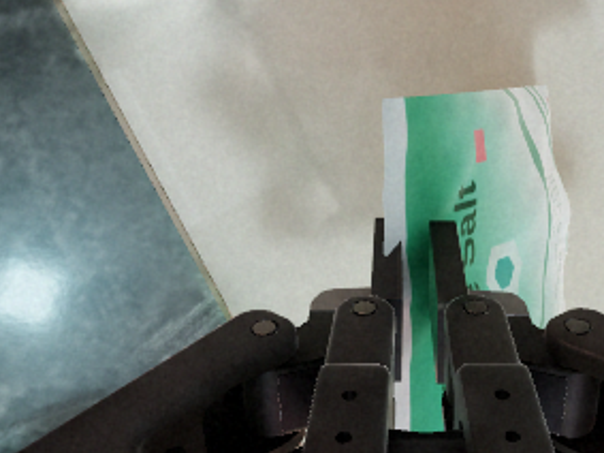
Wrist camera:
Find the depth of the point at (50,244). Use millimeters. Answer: Roughly 331 mm from the viewpoint.
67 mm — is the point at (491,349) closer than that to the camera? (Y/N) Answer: N
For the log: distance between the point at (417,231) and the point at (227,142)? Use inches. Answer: They're about 6.8 in apart.
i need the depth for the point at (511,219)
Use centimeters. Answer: It's roughly 22.2 cm from the lens.
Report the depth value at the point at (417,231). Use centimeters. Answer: About 17.8 cm from the camera.
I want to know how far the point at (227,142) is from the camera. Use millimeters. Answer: That's 335 mm.
